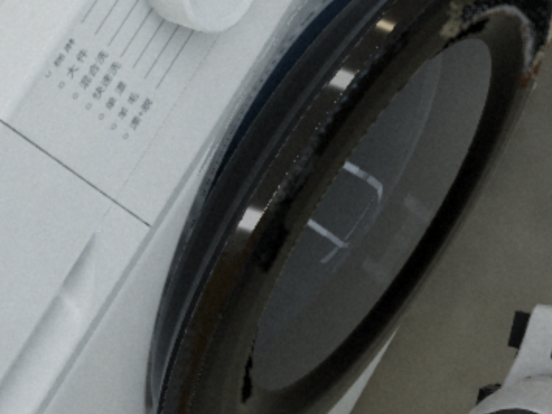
Query: Is pixel <48, 380> nearer the camera than the washing machine door @ <367, 153>, or is it the reverse?
Result: Pixel <48, 380>.
Query: The washing machine door @ <367, 153> to pixel <2, 263>, how far? (in cm)
Result: 27.6 centimeters.
Query: How far from the camera would you say pixel <389, 307> is? (in cm)
Result: 104.4 centimeters.
Query: What's the depth of pixel <83, 231> in this frame? (in cm)
Result: 62.8 centimeters.
Query: In the actual world, pixel <190, 242> is how far from pixel <83, 231>? (in cm)
Result: 11.4 centimeters.
Query: How far does the camera sit from pixel <237, 290>? (in cm)
Result: 69.8 centimeters.
